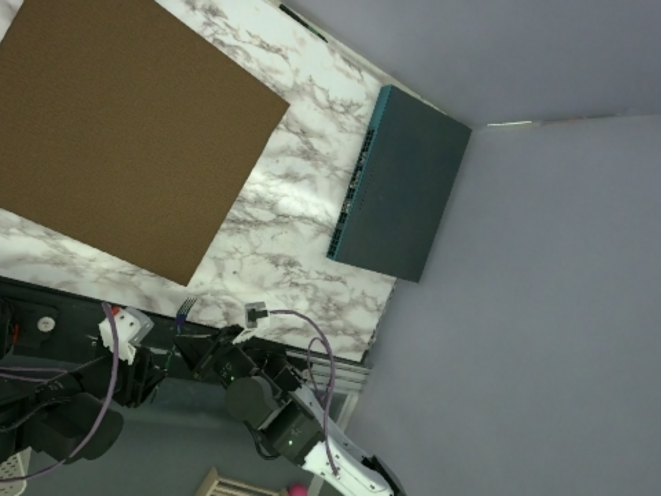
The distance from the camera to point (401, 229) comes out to 99.9cm.
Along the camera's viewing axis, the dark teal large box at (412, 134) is 95.1cm out.
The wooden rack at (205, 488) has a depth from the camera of 91.5cm.
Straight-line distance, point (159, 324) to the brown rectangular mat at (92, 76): 51.2cm.
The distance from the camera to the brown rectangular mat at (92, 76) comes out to 65.5cm.
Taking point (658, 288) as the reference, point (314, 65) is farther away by 20.1cm.
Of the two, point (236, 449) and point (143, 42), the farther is point (236, 449).
